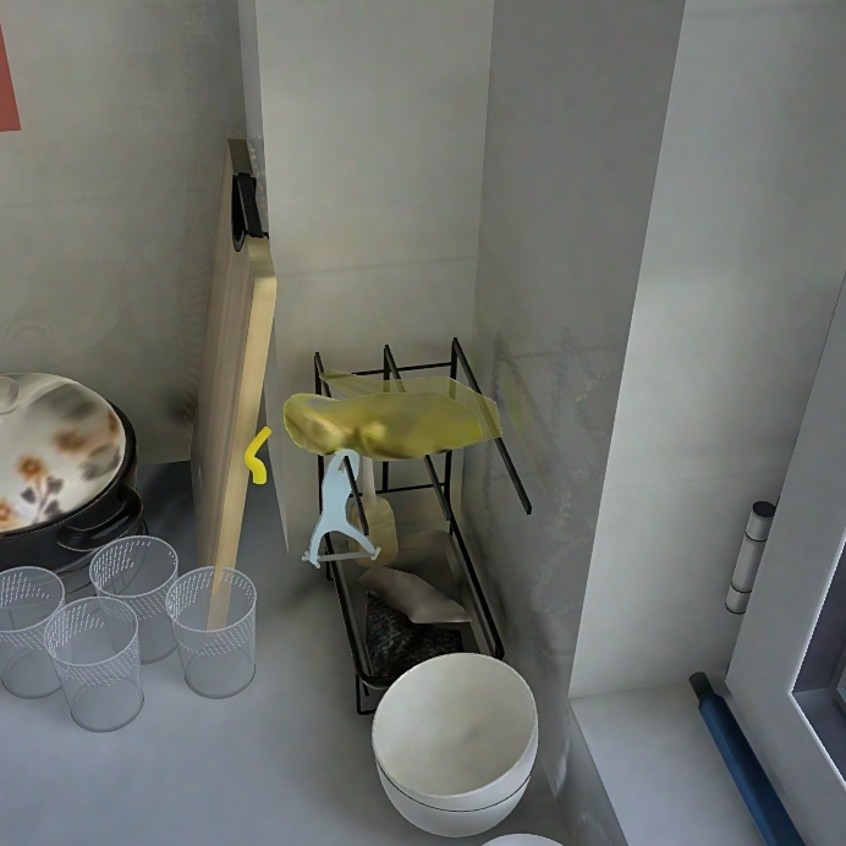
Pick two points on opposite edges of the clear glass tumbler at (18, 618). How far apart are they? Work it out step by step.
Real span ≈ 11.6 cm
Endpoints: (18, 567), (18, 697)
Apparent span = 697 - 567 = 130 px
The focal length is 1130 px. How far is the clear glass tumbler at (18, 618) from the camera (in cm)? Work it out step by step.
Depth = focal length × real span / apparent span = 1130 × 11.6 / 130 = 100.8 cm
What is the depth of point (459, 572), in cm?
106.7
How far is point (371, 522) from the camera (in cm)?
102.5
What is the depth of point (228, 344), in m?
0.97
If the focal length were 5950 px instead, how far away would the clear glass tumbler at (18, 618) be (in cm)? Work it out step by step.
Depth = focal length × real span / apparent span = 5950 × 11.6 / 130 = 530.9 cm
